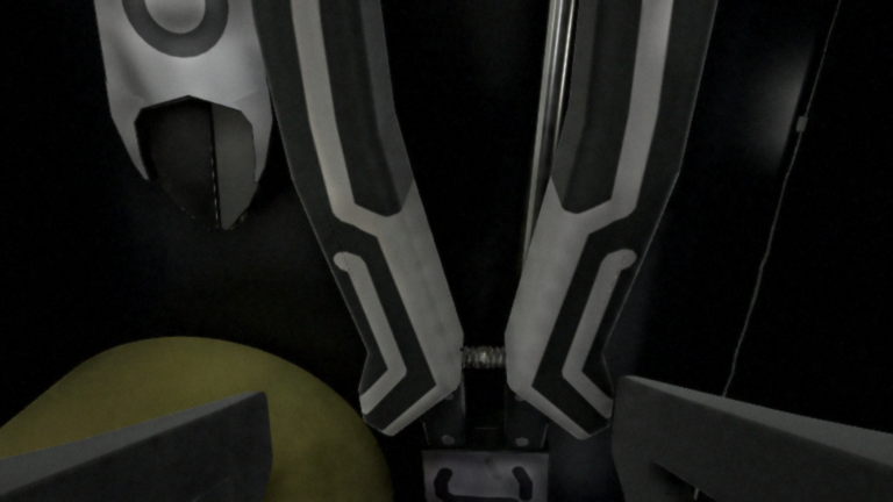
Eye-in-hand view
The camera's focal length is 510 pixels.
(1) Tell me the sideways offset of the spot at pixel (779, 403) relative to the end effector. Measure in centimetres.
Solution: 7 right
(2) Gripper pointing at the spot at pixel (166, 119) with under 3.4 centimeters of offset from its axis?
Solution: no
(3) How deep is the spot at pixel (779, 403) relative to the fingertips, in the gripper's pointing direction (centimetres)? Just the number.
Solution: 2
